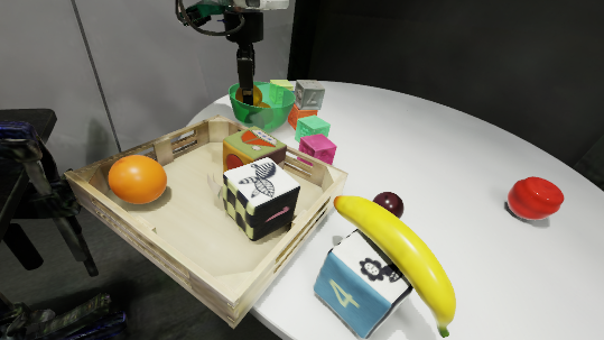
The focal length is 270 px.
<question>what depth is the grey block at pixel <315, 97> at
Measure in cm. A rough figure will do. Digits only.</question>
<answer>64</answer>
<question>What's the depth of the red toy fruit at pixel <533, 196> in this frame, in cm? A rough figure will do. Digits only.</question>
<answer>48</answer>
<question>Work out how far the toy banana at pixel <360, 216> is from the camera's viewpoint. Measure in cm. A rough figure will do. Digits only.</question>
<answer>30</answer>
<question>So which is further, the toy orange at pixel <130, 176> or the surface at <425, 14>?</question>
<answer>surface at <425, 14></answer>
